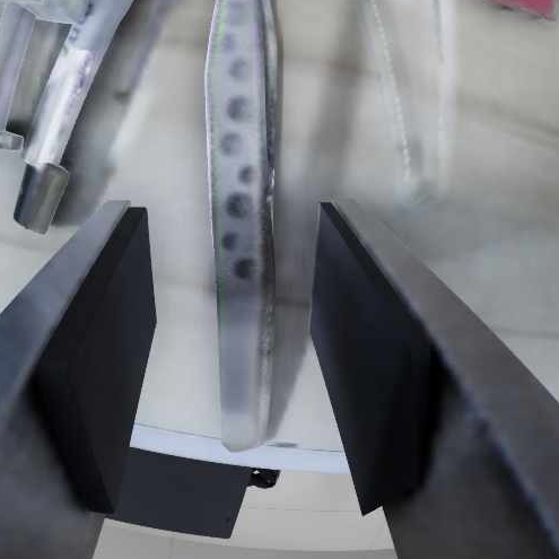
the tweezers near (245, 40) or the point at (546, 517) farther away: The tweezers near (245, 40).
sensor-to-point at (228, 95) distance: 6.3 centimetres.
deeper of the point at (160, 463) and the point at (218, 36): The point at (160, 463).
the point at (211, 180) depth estimate: 6.9 centimetres.
deeper object, the point at (325, 219) vs the point at (86, 549): The point at (86, 549).
